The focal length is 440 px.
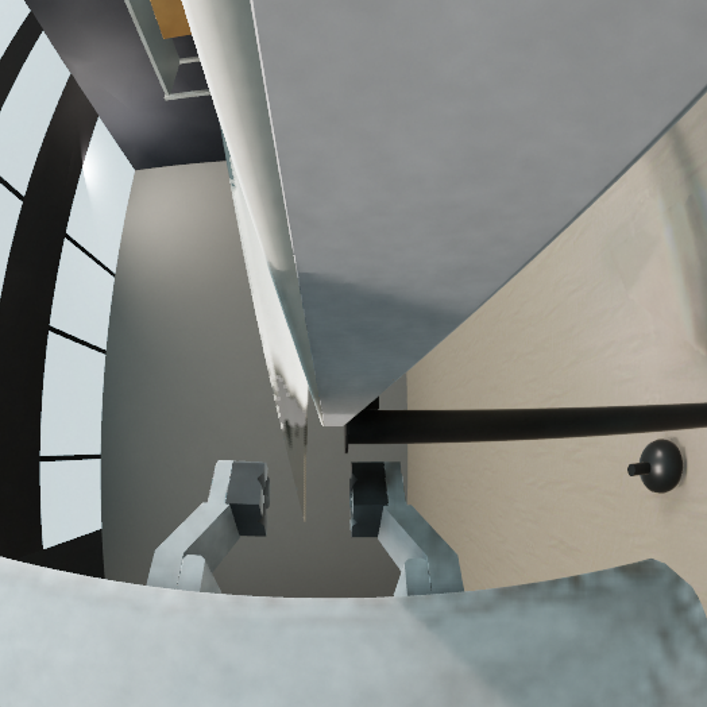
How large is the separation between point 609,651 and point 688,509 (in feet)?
2.719

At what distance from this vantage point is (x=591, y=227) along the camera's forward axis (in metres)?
0.988

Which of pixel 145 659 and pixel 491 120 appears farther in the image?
pixel 145 659

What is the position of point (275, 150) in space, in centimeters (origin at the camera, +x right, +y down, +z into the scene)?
(-0.4, -1.2, 2.3)

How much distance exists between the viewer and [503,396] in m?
1.605

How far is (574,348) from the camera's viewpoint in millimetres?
1103

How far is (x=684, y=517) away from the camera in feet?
2.041

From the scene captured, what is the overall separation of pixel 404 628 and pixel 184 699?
0.151 ft

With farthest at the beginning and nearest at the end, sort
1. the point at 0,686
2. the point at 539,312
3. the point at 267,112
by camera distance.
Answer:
the point at 539,312, the point at 0,686, the point at 267,112

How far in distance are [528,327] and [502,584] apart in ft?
3.191

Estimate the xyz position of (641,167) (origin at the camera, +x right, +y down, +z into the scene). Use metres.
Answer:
(0.634, -0.412, 0.754)

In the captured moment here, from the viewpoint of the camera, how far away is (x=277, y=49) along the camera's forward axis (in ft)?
0.051

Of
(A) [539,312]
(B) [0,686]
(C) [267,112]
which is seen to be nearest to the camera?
(C) [267,112]

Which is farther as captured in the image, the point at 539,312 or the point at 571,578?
the point at 539,312

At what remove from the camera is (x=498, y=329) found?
1671 mm

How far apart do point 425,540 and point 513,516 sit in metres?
1.546

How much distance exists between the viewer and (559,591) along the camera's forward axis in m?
0.081

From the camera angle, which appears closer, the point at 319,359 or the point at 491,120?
the point at 491,120

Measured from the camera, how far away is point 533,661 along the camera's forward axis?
68mm

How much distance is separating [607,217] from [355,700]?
3.695ft

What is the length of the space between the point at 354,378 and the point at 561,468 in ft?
4.032

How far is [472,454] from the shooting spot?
76.27 inches

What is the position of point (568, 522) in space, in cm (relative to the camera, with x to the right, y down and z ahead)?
(61.1, 46.5, 105.8)
